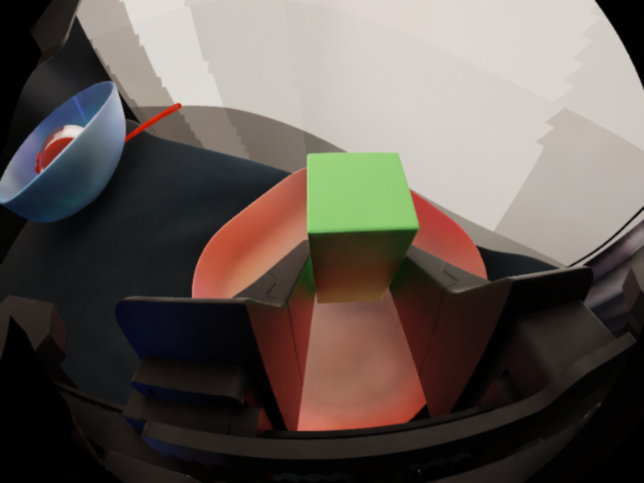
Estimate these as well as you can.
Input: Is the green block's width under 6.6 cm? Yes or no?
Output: yes
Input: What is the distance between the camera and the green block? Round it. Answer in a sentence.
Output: Along the camera's viewing axis, the green block is 7 cm out.
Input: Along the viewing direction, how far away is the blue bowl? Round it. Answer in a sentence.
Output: Measured from the camera, the blue bowl is 14 cm away.
